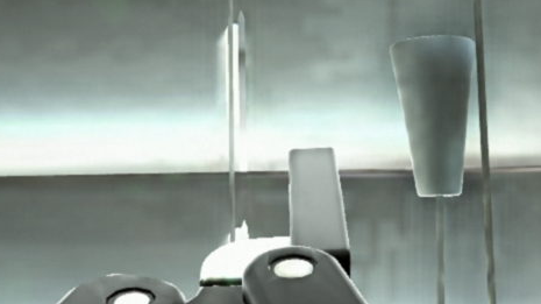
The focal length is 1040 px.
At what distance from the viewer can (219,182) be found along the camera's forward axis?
21.9cm

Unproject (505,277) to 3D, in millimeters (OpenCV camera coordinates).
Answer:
(51, 27, 224)

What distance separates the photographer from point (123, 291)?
0.117m

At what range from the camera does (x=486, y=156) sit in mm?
201

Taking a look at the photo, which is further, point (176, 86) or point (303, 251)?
point (176, 86)

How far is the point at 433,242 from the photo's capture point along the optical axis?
0.222 metres

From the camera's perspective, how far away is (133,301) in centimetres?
11.5

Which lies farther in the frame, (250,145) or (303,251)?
(250,145)

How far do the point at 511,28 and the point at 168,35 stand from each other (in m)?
0.075

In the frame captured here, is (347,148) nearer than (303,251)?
No

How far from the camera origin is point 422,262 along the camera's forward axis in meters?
0.223

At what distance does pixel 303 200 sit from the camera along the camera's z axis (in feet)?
0.470

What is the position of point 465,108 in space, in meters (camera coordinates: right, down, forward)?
(0.039, -0.008, 0.204)

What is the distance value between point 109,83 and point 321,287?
0.397 ft

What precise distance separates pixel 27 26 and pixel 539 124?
114 millimetres

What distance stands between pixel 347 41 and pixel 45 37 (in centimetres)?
6.5

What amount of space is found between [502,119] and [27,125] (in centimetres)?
10.4

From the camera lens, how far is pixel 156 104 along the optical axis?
226 millimetres

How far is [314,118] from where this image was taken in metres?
0.228

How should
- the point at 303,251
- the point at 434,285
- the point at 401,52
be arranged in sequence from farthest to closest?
1. the point at 434,285
2. the point at 401,52
3. the point at 303,251

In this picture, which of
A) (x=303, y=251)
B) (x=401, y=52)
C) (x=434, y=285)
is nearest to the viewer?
(x=303, y=251)

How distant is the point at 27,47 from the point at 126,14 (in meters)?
0.022

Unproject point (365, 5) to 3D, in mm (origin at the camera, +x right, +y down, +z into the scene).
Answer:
(21, -32, 223)
